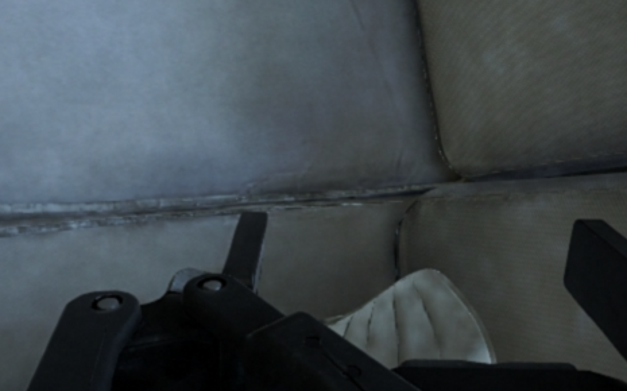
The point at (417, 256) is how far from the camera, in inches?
approximately 16.4 inches
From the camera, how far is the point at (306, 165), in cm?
approximately 42.4 centimetres
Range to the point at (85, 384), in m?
approximately 0.084 metres
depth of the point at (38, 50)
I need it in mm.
approximately 329 millimetres
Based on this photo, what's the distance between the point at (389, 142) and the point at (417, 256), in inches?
approximately 3.9 inches
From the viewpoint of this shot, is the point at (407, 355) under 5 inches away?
no
